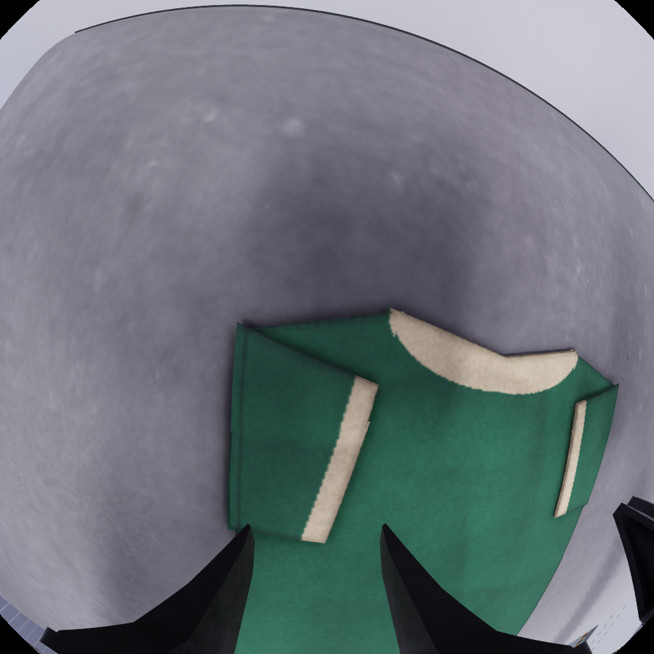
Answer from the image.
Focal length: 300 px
I need to know: is point column 488, row 163 nearer the camera than point column 311, row 329 is? Answer yes or no.
Answer: No.
From this vantage point, how far off is point column 228, row 496, in millimetres?
Answer: 150 millimeters.
How far is point column 374, row 95 located from point column 301, row 27, in millimetres?
Answer: 124 millimeters
what depth is point column 301, row 27 at
I need it in millimetres.
Answer: That's 185 millimeters.
